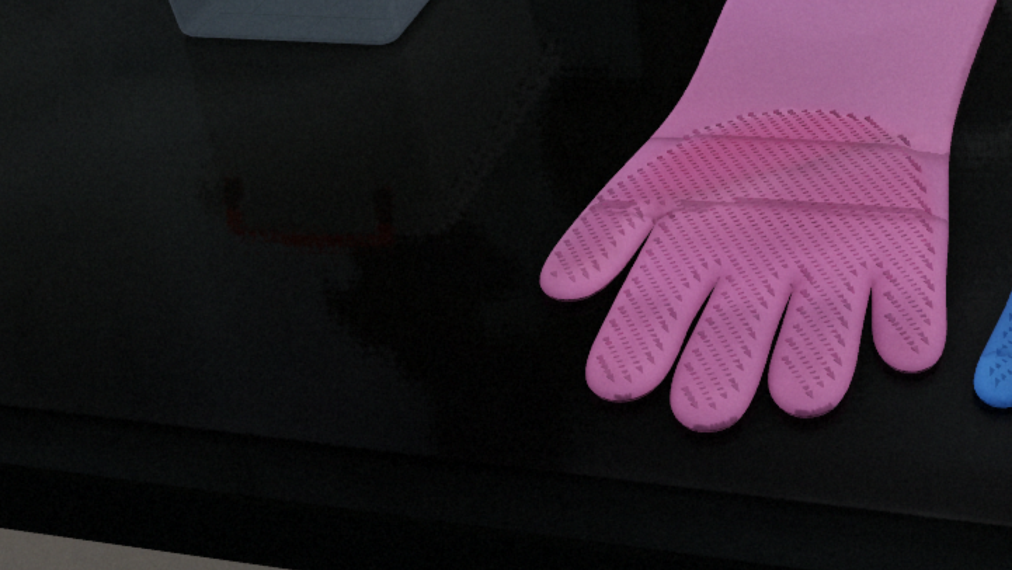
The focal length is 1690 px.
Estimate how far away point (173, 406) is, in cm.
59.7
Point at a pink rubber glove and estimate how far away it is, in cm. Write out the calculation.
Location: (828, 188)
Endpoints: (613, 176), (948, 228)
Span in the image = √((948 − 613)² + (228 − 176)²) = 339 px
Real span ≈ 14.0 cm
Distance = focal length × real span / span in the image = 1690 × 14.0 / 339 = 69.8 cm
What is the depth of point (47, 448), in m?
0.584
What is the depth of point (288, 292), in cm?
64.7
